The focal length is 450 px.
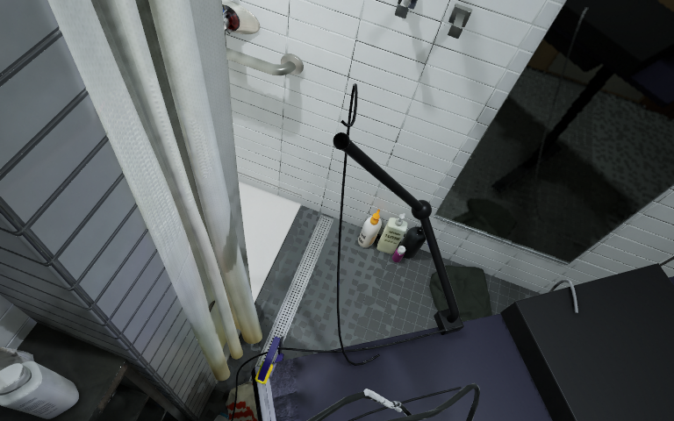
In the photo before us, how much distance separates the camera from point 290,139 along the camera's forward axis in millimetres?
1887

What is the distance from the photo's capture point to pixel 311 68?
5.085 ft

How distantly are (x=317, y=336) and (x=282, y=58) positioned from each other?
1.143 metres

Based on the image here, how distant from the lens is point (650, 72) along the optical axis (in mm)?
1179

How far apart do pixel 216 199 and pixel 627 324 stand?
0.956m

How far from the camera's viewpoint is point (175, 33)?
1.831ft

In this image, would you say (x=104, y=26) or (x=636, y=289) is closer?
(x=104, y=26)

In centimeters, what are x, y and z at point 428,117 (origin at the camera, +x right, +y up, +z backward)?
(31.9, 32.2, -155.3)

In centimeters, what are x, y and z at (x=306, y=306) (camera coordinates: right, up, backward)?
(-13.5, -42.9, -199.2)

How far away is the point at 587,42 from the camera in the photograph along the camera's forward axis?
1171 millimetres

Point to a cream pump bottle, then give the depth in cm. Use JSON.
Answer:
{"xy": [399, 229], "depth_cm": 199.3}

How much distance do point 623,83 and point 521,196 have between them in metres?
0.563

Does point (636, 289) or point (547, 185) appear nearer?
point (636, 289)

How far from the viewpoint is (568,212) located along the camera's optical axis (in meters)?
1.689

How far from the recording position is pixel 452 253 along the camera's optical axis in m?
2.166

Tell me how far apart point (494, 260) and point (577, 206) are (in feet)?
1.756

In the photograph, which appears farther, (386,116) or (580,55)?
(386,116)

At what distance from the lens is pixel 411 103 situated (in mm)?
1531

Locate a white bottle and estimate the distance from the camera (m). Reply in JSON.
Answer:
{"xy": [27, 389], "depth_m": 0.712}
